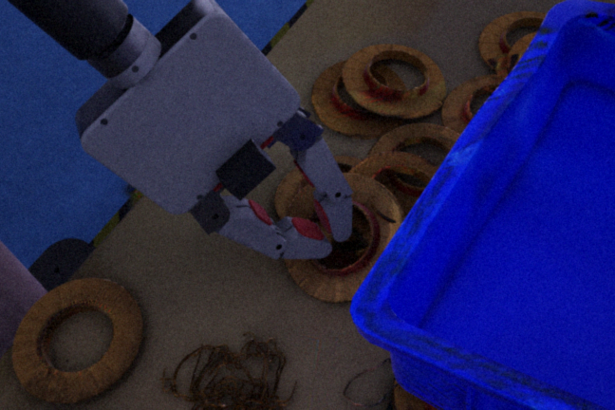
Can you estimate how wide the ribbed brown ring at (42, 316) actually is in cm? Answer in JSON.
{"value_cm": 13.5}
